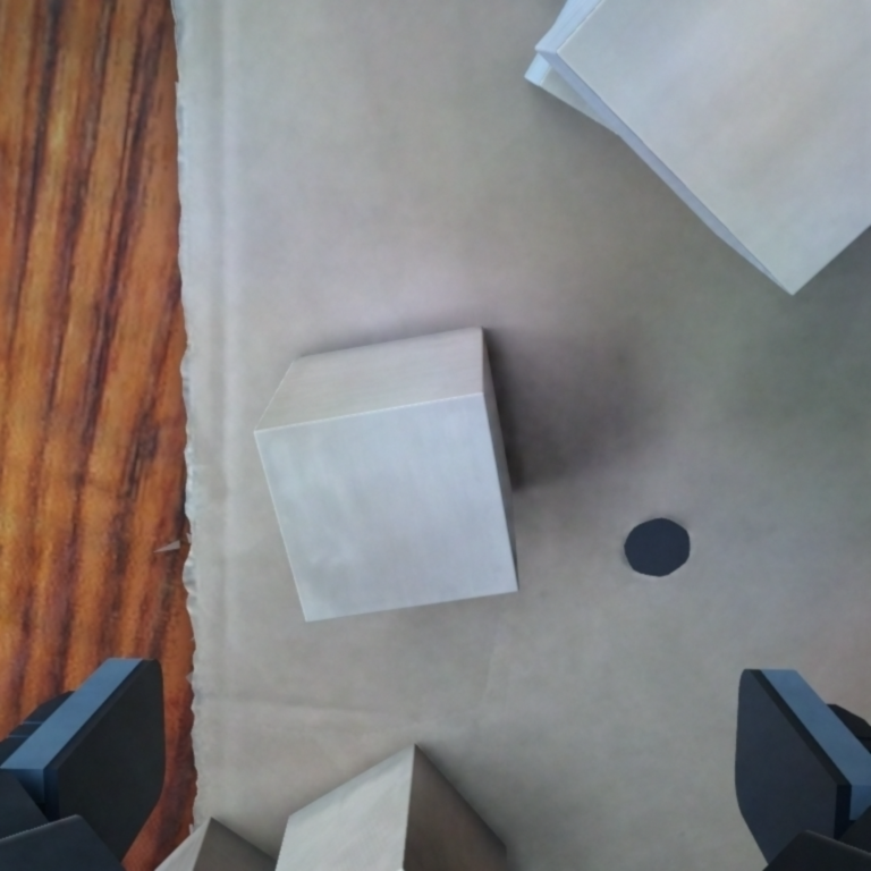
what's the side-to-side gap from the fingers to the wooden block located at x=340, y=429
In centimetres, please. Left: 2.9 centimetres
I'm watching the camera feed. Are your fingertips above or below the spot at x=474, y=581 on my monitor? Below
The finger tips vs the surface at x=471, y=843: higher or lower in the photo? Higher
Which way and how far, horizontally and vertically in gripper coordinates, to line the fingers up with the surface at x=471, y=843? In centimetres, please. Right: 0.5 centimetres, then down: 13.0 centimetres
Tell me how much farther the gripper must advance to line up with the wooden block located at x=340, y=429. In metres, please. 0.098 metres
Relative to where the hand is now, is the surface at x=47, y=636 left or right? Left
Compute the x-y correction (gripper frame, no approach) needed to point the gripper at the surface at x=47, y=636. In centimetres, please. Left: 15.0 centimetres, then down: 5.9 centimetres
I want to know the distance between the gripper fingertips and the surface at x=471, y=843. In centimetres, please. 22.4 centimetres
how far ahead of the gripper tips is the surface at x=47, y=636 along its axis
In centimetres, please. 19.3 centimetres
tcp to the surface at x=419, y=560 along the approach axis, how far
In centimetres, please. 10.8 centimetres
